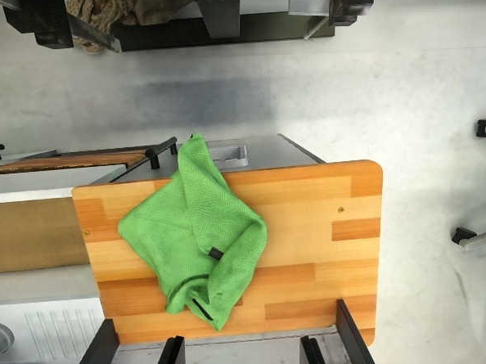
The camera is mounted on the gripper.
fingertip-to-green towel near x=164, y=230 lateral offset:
Left 10.4 centimetres
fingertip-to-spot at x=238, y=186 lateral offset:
Left 0.7 centimetres
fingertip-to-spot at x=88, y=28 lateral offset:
Left 17.3 centimetres
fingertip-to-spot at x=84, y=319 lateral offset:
Left 23.1 centimetres
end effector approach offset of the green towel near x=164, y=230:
24.2 centimetres
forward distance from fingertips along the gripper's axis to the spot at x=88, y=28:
22.0 centimetres
